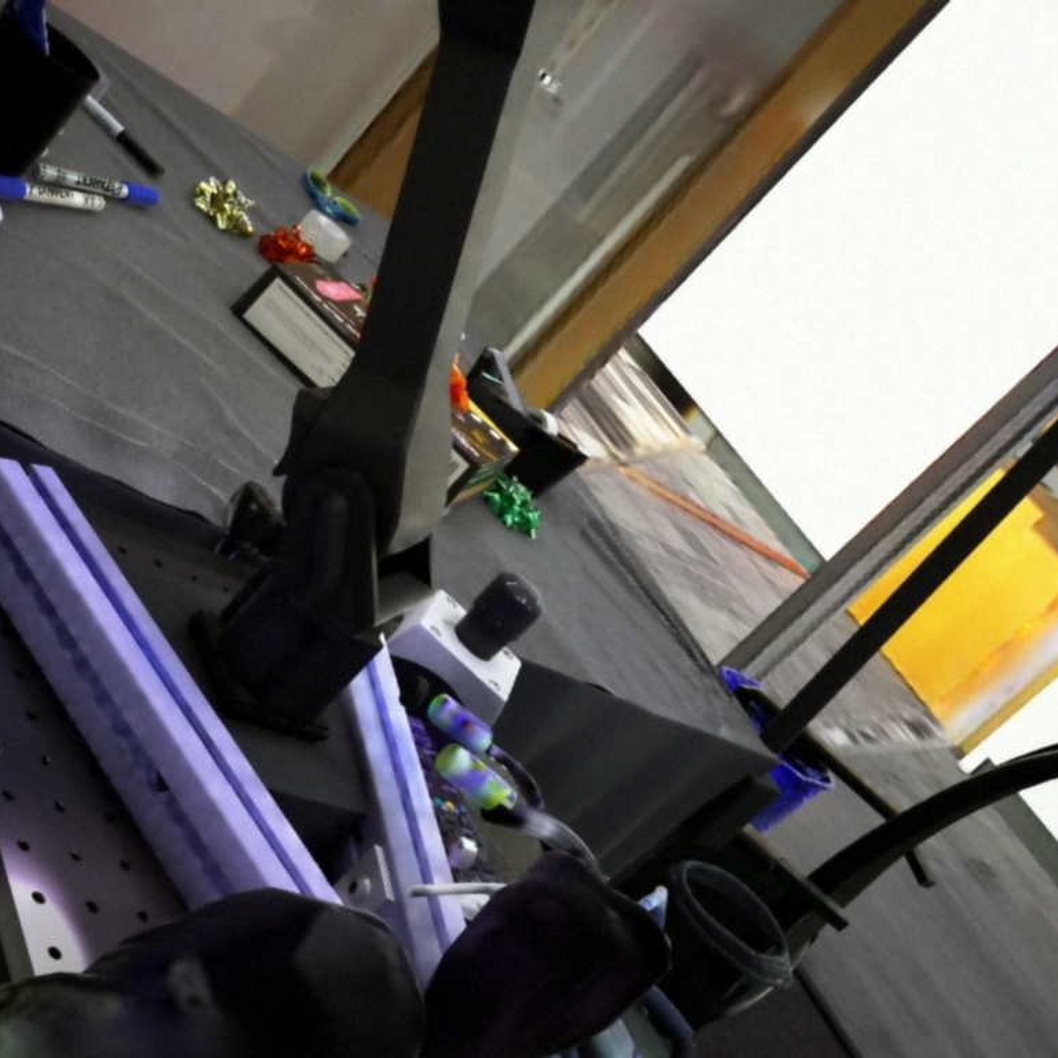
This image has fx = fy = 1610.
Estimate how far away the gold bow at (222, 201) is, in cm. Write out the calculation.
Actual size ≈ 7.0 cm
Edge pixels: (202, 181), (253, 232)
Apparent size = sqrt((253 - 202)^2 + (232 - 181)^2) = 72 px
Distance = focal length * actual size / apparent size = 1610 * 7.0 / 72 = 156.5 cm
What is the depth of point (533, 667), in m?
1.219
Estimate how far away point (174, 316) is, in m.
1.235
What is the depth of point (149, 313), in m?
1.196
